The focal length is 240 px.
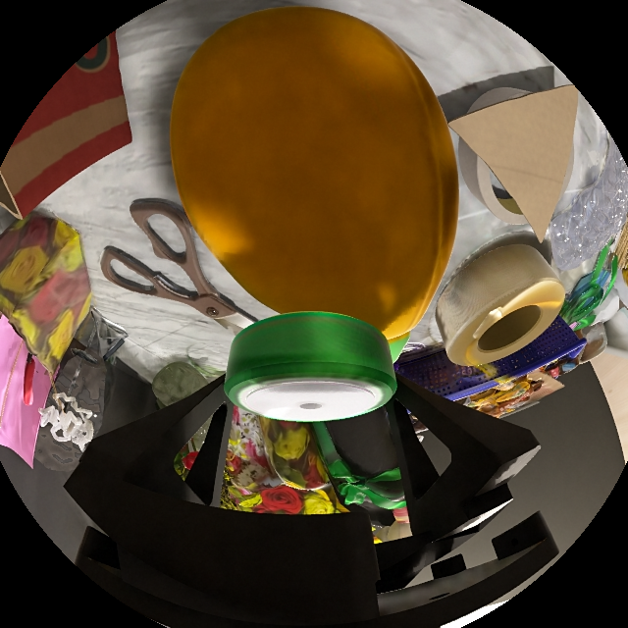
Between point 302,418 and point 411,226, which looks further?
point 302,418

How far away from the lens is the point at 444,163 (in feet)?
0.20

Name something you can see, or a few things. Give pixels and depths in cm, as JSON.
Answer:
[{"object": "green ribbon spool", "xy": [320, 380], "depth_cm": 7.8}, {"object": "translucent glittery plastic sheet", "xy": [570, 234], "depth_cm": 11.9}, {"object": "brown handled scissors", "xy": [218, 310], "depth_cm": 20.8}, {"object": "large beige tape roll", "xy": [472, 322], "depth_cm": 16.5}, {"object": "rose print box", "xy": [55, 293], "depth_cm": 12.0}, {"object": "brown cardboard triangle", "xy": [518, 136], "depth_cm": 6.9}]

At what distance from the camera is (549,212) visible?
10.0 cm

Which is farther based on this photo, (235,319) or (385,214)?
(235,319)

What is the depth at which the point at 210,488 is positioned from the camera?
0.07 m

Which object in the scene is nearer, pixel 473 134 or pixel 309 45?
pixel 309 45

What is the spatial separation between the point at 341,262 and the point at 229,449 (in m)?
0.33

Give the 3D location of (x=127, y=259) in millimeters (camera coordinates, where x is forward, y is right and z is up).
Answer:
(157, -160, 46)

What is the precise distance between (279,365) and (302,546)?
0.174 ft

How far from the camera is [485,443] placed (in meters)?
0.04

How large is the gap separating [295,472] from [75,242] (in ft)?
1.03

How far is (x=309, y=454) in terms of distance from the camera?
238 mm

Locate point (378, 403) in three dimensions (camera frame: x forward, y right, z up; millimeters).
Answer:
(105, 31, -43)

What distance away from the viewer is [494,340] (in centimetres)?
21.8

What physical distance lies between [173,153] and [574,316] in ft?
1.73

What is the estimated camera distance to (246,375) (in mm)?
78

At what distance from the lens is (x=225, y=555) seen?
0.02 m
